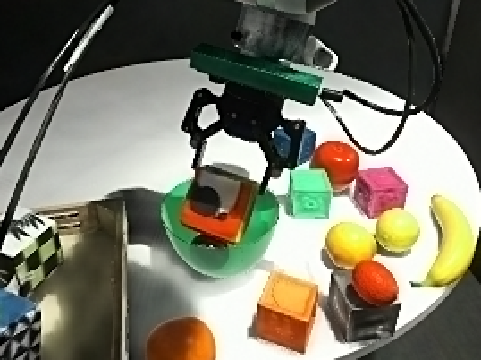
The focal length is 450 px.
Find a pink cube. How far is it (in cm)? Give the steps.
Pixel: (376, 185)
Edge pixels: (354, 192), (407, 192)
Size in pixels = 407 - 354 = 53 px
Actual size ≈ 7.5 cm
Distance = focal length × actual size / size in pixels = 450 × 7.5 / 53 = 63.7 cm
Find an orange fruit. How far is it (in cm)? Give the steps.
Pixel: (170, 344)
Edge pixels: (145, 353), (216, 353)
Size in pixels = 216 - 145 = 71 px
Actual size ≈ 7.0 cm
Distance = focal length × actual size / size in pixels = 450 × 7.0 / 71 = 44.4 cm
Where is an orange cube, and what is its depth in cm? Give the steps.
Pixel: (288, 294)
Edge pixels: (276, 343), (296, 277)
Size in pixels = √((296 - 276)² + (343 - 277)²) = 69 px
Actual size ≈ 7.4 cm
Distance = focal length × actual size / size in pixels = 450 × 7.4 / 69 = 48.3 cm
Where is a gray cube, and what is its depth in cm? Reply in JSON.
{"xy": [363, 325], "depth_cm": 48.4}
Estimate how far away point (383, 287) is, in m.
0.45
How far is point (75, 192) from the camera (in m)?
0.78
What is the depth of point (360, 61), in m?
1.48
